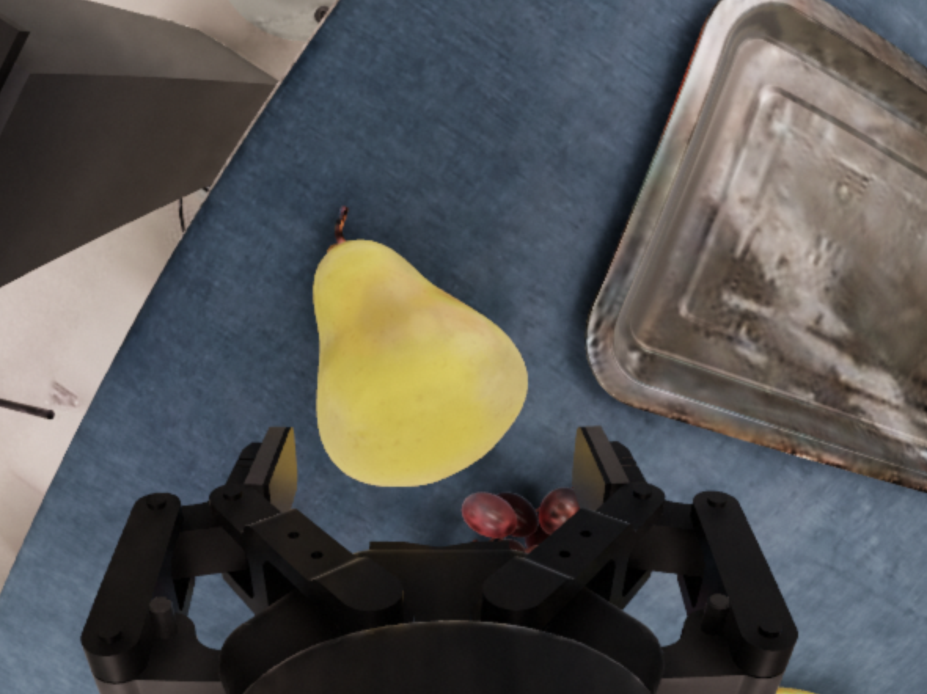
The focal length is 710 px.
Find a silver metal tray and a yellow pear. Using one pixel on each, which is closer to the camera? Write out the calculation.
Silver metal tray: at (809, 314), depth ≈ 29.1 cm
Yellow pear: at (395, 424), depth ≈ 22.0 cm
Comparison: 22.0 < 29.1
Answer: yellow pear
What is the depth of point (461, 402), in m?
0.22
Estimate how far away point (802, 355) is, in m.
0.30
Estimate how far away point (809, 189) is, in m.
0.28
